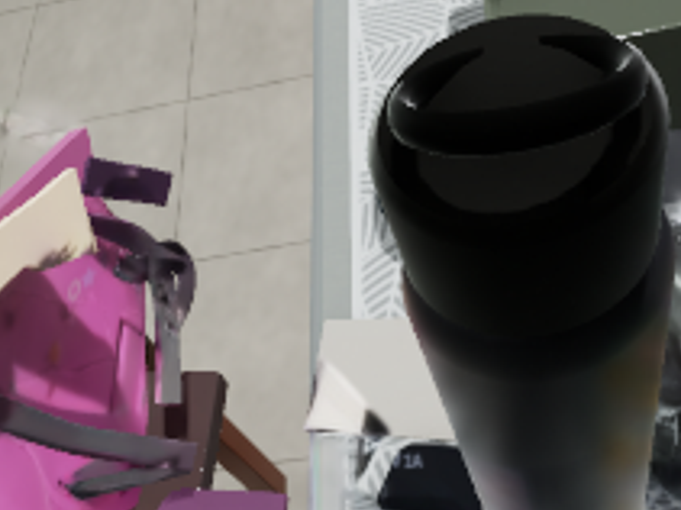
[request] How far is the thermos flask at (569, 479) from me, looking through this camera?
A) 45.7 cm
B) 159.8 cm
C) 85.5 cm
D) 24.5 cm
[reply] D) 24.5 cm
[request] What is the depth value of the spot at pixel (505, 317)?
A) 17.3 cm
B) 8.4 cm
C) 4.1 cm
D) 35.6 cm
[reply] A) 17.3 cm
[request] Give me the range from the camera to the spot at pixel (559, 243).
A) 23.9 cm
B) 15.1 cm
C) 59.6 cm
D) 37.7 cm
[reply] B) 15.1 cm
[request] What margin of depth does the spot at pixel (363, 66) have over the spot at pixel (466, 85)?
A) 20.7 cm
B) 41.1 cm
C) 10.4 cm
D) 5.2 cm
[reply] B) 41.1 cm
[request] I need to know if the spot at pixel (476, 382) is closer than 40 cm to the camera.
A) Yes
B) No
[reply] A) Yes
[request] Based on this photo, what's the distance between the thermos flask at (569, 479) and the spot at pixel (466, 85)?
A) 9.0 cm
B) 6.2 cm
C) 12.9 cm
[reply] C) 12.9 cm
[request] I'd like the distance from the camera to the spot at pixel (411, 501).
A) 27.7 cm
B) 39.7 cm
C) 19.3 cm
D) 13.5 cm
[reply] B) 39.7 cm
